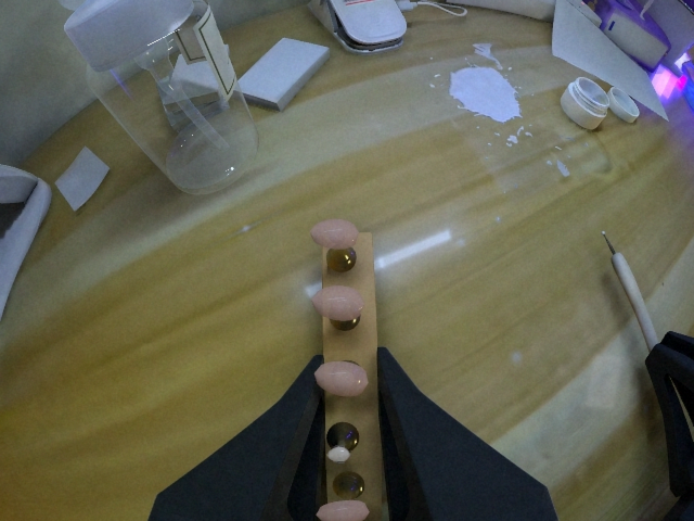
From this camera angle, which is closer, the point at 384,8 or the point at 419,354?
the point at 419,354

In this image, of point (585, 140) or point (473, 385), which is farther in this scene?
point (585, 140)

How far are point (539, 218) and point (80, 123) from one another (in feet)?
1.18

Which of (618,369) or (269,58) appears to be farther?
(269,58)

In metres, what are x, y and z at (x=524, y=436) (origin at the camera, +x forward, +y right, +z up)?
(0.111, 0.081, -0.081)

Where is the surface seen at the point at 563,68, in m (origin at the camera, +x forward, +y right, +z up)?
(0.186, 0.185, 0.164)

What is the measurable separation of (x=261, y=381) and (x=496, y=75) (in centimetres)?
23.9

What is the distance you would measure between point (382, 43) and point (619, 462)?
0.30 meters

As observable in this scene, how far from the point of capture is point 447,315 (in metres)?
0.13

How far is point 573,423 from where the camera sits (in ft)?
0.36

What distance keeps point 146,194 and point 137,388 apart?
110 millimetres

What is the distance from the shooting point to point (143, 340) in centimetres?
13.1

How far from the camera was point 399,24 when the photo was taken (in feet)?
0.57

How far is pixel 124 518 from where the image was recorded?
99 millimetres

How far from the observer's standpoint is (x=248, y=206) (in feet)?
0.50

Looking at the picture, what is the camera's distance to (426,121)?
165 mm

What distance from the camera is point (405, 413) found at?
0.197 ft

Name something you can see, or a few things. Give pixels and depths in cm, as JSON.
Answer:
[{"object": "clear plastic bottle", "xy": [180, 129], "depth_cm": 10.5}, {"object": "white paper sheet", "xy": [588, 47], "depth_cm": 19.2}]
